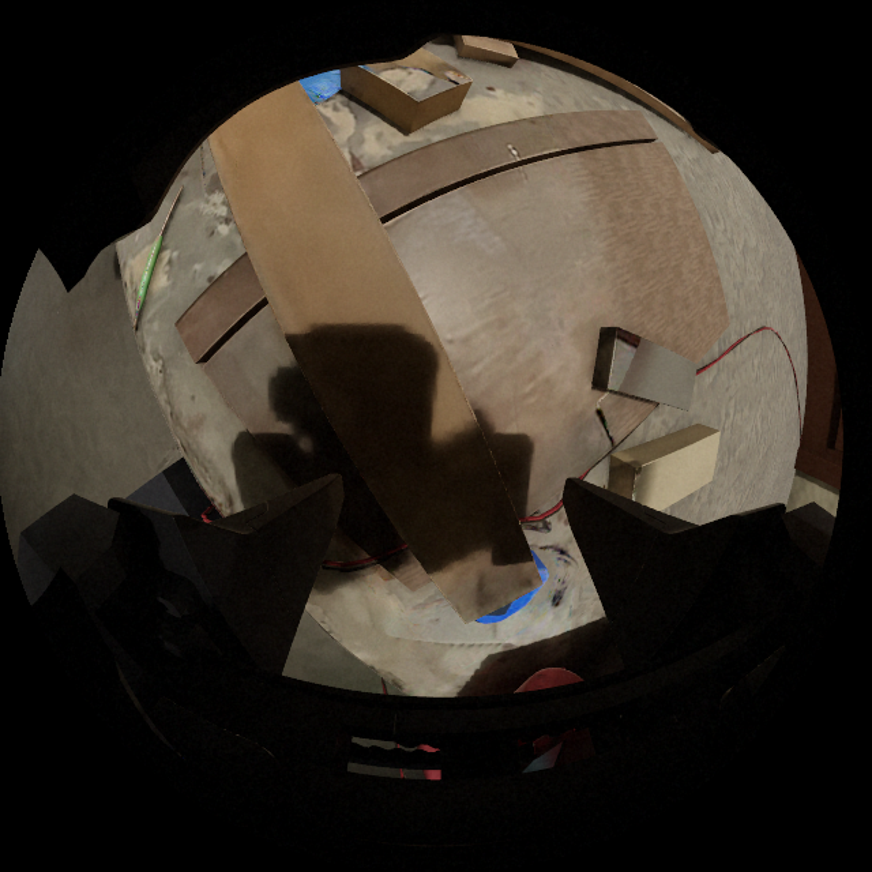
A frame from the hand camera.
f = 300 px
Along the gripper's forward direction, how far do the fingertips have left to pixel 423,284 in inches?
2.9 in more.
Depth reading at the long light wooden plank at pixel 442,496 in inches?
I'd say 5.3 in.
How far do I shift left or right to line up with the long light wooden plank at pixel 442,496 in inches?
0.2 in to the left, roughly.
